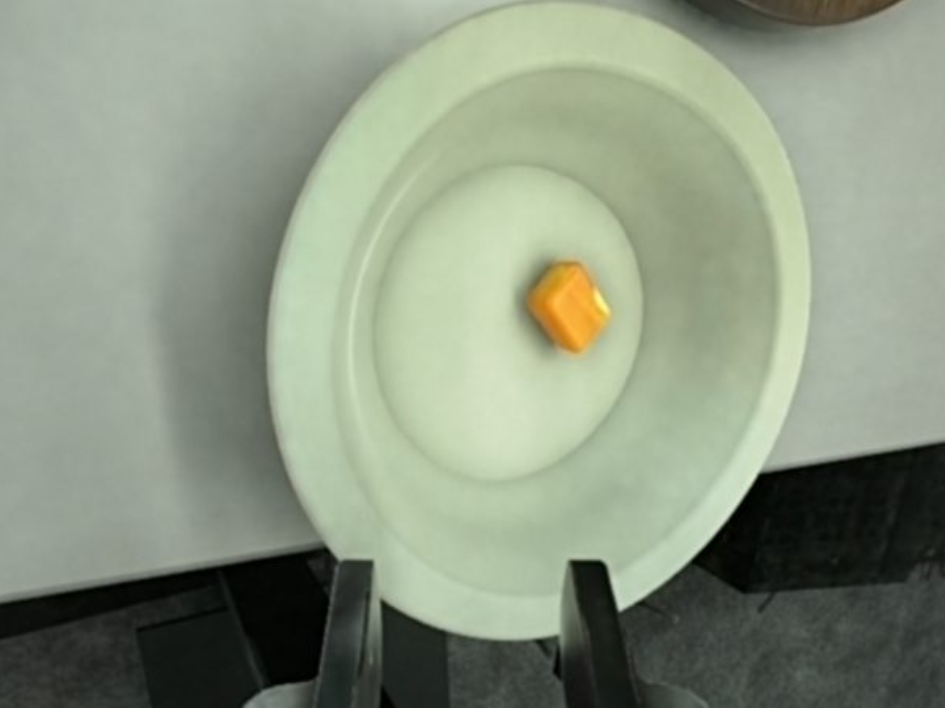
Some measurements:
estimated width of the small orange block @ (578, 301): 18 millimetres.
